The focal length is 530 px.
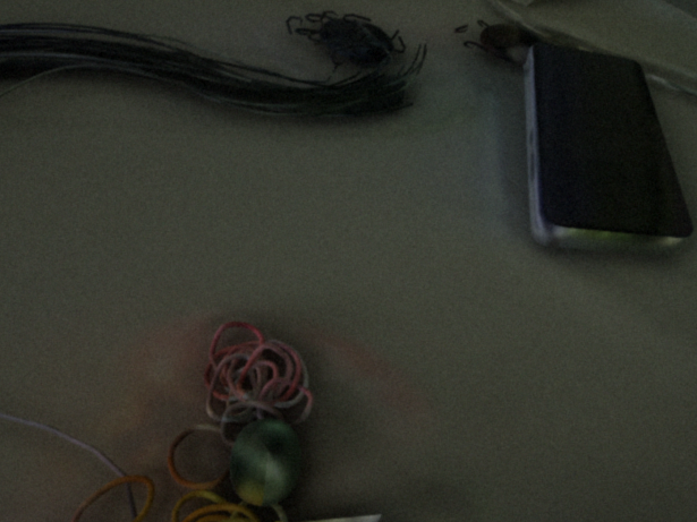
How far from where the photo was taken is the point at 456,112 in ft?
0.905

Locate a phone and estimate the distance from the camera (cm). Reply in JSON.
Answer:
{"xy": [606, 188], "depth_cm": 23.0}

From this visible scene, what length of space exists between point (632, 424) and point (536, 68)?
0.203 m

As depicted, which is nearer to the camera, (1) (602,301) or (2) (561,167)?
(1) (602,301)

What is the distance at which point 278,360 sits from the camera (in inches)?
6.50

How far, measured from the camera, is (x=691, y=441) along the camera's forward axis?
6.66 inches

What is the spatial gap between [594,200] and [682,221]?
0.041 m

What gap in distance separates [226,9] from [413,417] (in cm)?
25.2

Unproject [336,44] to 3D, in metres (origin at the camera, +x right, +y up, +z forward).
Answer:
(-0.006, 0.115, 0.286)

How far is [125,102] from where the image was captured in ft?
0.771

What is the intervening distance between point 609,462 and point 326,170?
15.2 centimetres

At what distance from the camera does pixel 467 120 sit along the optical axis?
0.273 meters

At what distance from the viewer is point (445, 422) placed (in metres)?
0.160

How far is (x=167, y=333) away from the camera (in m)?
0.165

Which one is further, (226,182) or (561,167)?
(561,167)

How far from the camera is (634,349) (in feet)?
0.627

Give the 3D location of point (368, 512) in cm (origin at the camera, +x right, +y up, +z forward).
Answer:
(0.5, -6.7, 14.0)

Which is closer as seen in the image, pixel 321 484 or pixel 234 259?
pixel 321 484
